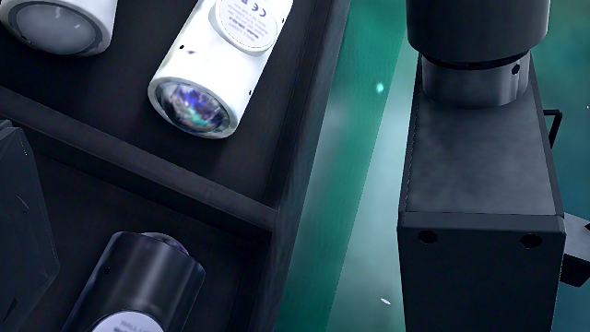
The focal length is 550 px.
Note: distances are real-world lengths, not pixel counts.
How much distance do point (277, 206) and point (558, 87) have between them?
16.21 inches

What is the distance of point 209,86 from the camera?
284 millimetres

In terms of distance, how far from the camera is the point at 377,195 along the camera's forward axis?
40.6 cm

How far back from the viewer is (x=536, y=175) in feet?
0.528

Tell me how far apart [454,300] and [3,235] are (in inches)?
5.25

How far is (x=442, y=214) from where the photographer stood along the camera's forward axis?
155 mm

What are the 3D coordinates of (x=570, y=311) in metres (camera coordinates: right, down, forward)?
(0.239, 0.126, 0.480)

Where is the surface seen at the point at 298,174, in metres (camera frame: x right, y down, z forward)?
(0.002, 0.005, 0.327)

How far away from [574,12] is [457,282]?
0.616m

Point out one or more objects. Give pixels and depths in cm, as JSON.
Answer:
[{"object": "white cylinder", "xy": [220, 68], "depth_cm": 29.1}]

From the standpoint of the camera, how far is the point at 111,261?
24.7 centimetres

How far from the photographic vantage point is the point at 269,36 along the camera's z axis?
1.024 feet

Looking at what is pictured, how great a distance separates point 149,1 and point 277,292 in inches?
7.65

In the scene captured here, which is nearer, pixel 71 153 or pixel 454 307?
pixel 454 307

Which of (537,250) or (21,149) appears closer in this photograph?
(21,149)

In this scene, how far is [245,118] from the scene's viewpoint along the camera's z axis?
0.353 m

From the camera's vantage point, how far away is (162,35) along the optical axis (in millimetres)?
341

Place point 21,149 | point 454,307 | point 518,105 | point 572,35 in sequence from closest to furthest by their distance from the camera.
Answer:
point 21,149 < point 454,307 < point 518,105 < point 572,35
